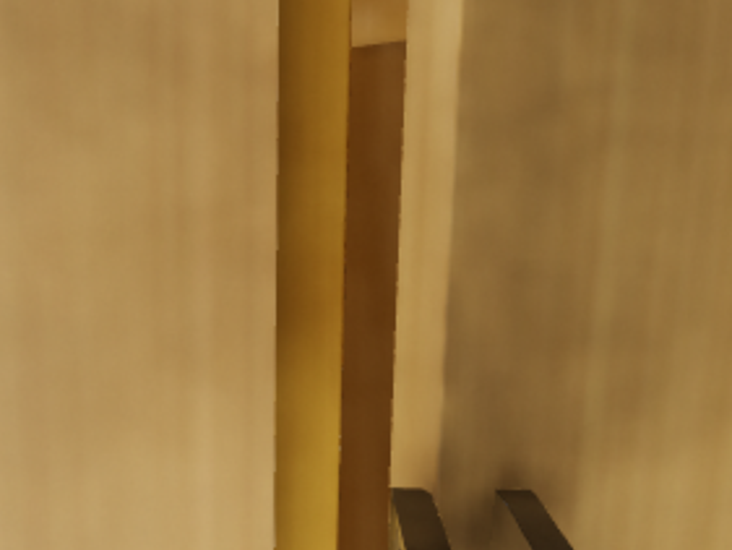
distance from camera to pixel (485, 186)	155 millimeters
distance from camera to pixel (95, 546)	169 millimeters
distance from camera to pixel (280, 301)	199 millimeters
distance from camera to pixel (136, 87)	160 millimeters
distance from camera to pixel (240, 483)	181 millimeters
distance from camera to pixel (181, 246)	168 millimeters
